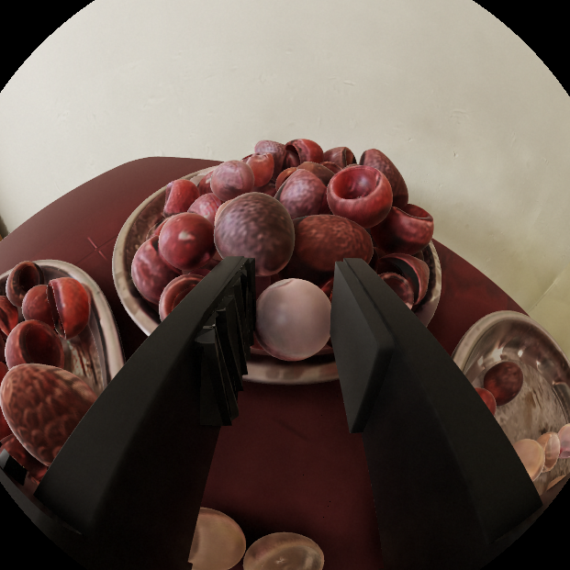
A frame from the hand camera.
Query: What's the straight distance from point (314, 188) over to point (351, 174)?
1) 7.3 centimetres
2) 2.4 centimetres
3) 4.1 centimetres
4) 12.7 centimetres
Result: 2
Query: What's the straight distance from point (520, 379) over to point (254, 484)?
1) 8.0 centimetres
2) 17.4 centimetres
3) 3.7 centimetres
4) 1.7 centimetres
Result: 2
Query: What's the straight distance from point (440, 339) over to point (407, 221)?
1) 43.9 centimetres
2) 8.9 centimetres
3) 25.8 centimetres
4) 15.1 centimetres
Result: 2
Query: Could you figure out which of point (205, 90) and point (440, 339) is farther away?
1) point (205, 90)
2) point (440, 339)
Result: 1
Query: Which is further into the scene, point (254, 484) or point (351, 174)?
1) point (254, 484)
2) point (351, 174)
Result: 2
Query: How far off is point (314, 188) from whoever took this picture?
1) 7.1 centimetres
2) 13.1 centimetres
Result: 2
Query: What distance separates point (407, 221) from the camera?
1) 12.4 centimetres
2) 26.4 centimetres
Result: 1
Query: For this image, determine the depth of point (520, 379).
1) 17.4 centimetres
2) 9.2 centimetres
Result: 2
